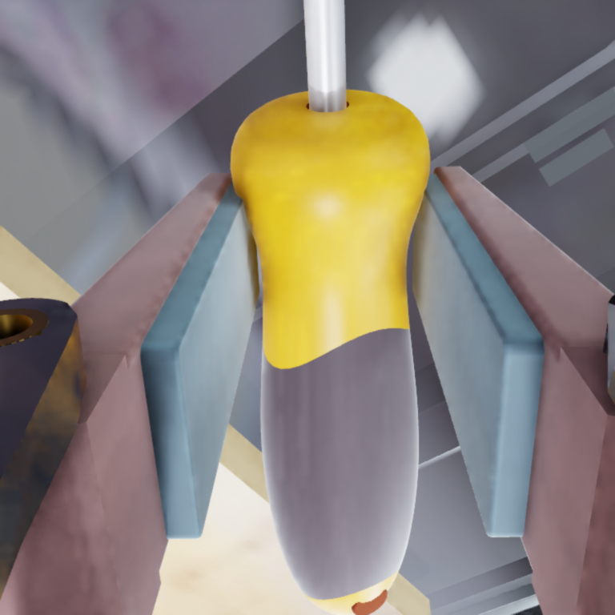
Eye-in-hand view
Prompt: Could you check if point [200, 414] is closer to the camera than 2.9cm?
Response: no

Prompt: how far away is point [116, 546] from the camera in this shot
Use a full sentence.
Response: The distance from the camera to point [116, 546] comes out to 4.7cm.

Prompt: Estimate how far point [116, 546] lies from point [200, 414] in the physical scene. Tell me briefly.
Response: Between point [200, 414] and point [116, 546], the distance is 1.7cm.

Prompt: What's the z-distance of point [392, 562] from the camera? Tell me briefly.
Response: The range from the camera to point [392, 562] is 13.6cm.

